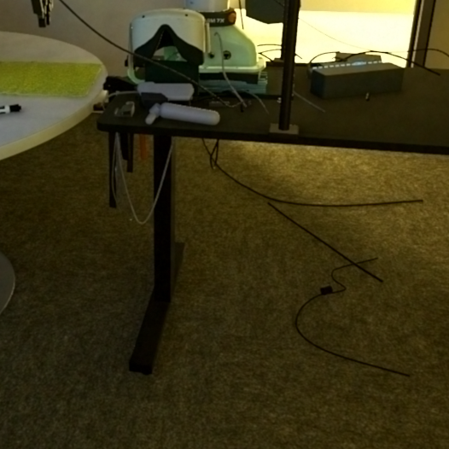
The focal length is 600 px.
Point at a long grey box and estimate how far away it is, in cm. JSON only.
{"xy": [375, 78], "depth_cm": 149.3}
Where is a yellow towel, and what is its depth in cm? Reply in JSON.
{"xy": [50, 78], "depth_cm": 168.6}
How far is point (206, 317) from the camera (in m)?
1.855
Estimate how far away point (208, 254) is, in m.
2.173
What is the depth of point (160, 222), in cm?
171.5
